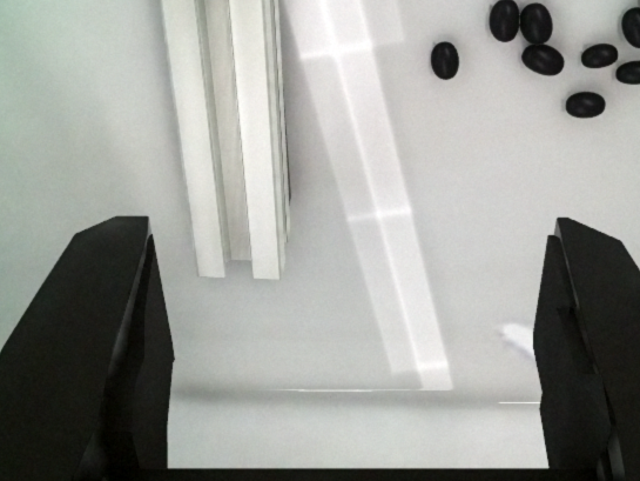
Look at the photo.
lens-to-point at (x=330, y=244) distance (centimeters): 25.9
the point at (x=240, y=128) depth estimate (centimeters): 20.7
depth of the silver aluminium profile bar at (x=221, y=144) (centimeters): 21.8
